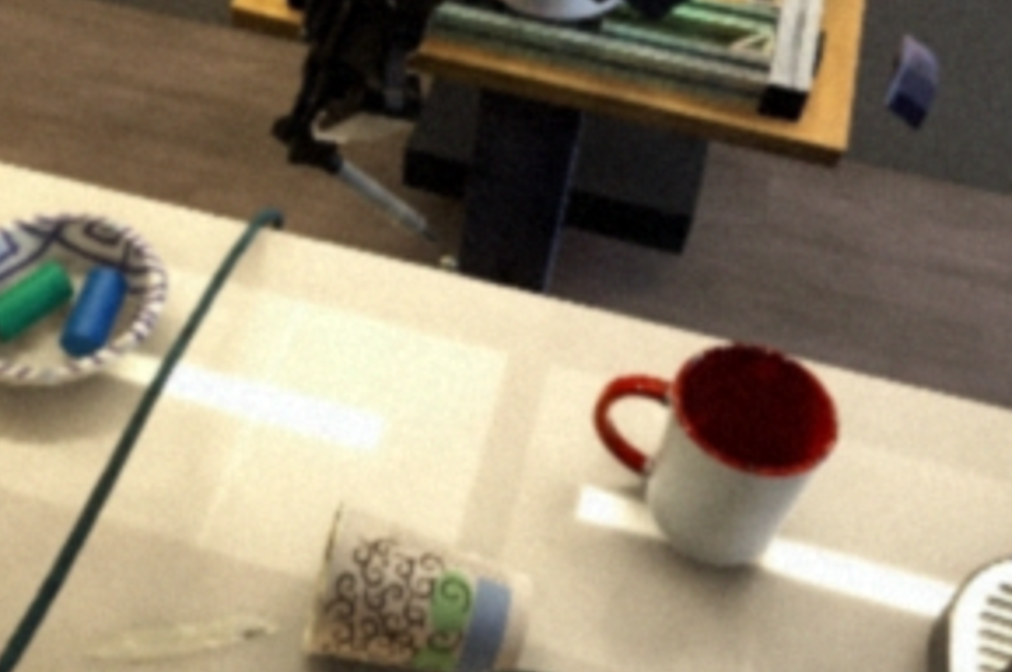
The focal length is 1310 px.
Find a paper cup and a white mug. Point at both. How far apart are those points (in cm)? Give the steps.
Paper cup: pixel (439, 600), depth ≈ 69.7 cm
White mug: pixel (730, 512), depth ≈ 73.9 cm
Difference across the image ≈ 17.1 cm
Depth difference = 73.9 - 69.7 = 4.2 cm
Distance = sqrt(difference across the image^2 + depth difference^2) = sqrt(17.1^2 + 4.2^2) = 17.6 cm
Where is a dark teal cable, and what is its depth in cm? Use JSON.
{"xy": [75, 544], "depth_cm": 62.4}
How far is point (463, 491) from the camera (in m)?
0.819
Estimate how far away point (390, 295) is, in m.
0.924
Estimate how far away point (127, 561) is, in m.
0.785
